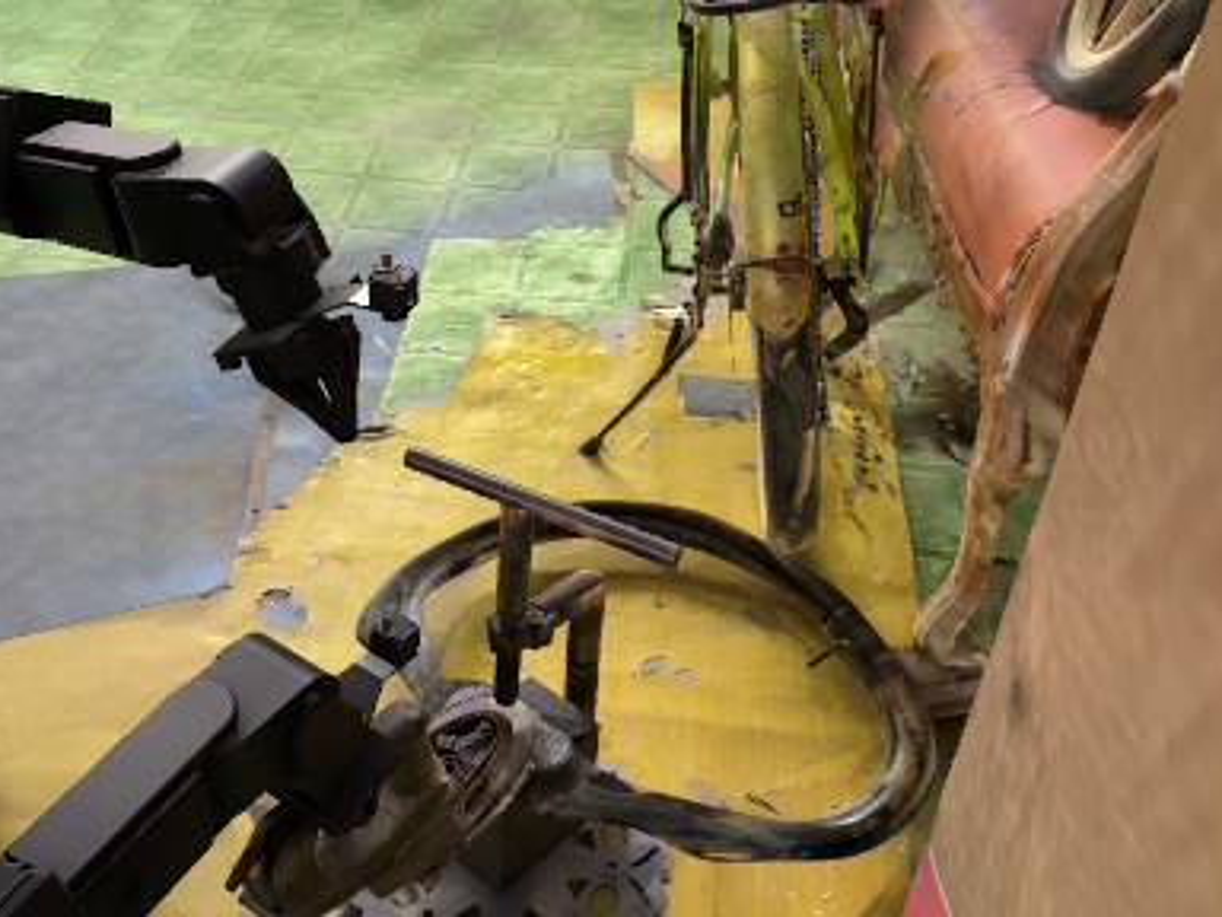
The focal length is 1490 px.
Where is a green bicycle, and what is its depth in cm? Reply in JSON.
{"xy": [784, 195], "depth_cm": 122.9}
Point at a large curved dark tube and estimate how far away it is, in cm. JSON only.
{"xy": [892, 794], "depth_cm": 123.4}
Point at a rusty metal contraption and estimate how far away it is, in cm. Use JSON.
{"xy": [520, 625], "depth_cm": 110.4}
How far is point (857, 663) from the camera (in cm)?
141.9
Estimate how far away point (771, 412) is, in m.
1.298
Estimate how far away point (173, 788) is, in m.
0.798
